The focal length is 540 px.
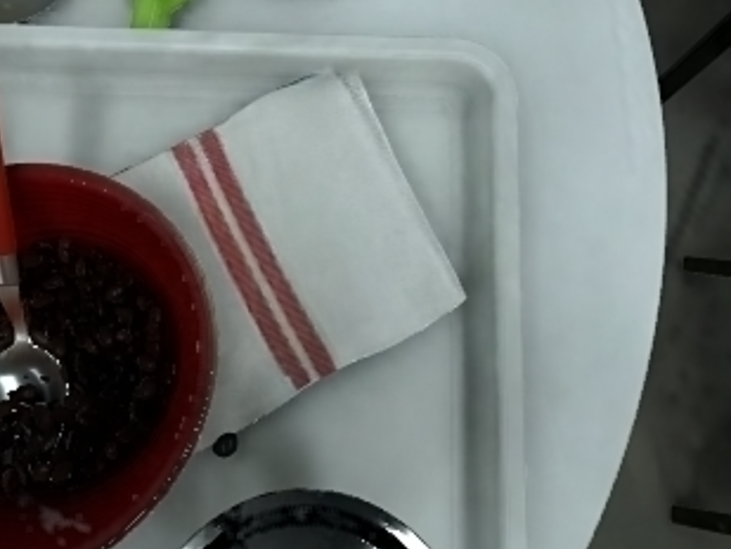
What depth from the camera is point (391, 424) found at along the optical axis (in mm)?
277

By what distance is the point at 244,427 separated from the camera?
0.859 ft

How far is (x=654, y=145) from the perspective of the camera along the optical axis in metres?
0.325

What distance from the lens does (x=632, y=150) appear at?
323 millimetres

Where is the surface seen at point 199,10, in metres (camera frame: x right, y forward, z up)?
(-0.103, 0.295, 0.156)

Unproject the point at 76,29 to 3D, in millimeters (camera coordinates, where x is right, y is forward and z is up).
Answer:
(-155, 251, 128)

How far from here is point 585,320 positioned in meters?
0.305

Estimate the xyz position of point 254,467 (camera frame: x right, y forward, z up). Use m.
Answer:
(-0.060, 0.264, -0.091)

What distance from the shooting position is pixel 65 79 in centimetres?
26.8

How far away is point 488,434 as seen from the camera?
0.265 m

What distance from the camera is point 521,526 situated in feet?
0.832

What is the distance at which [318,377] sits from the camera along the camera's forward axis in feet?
0.858
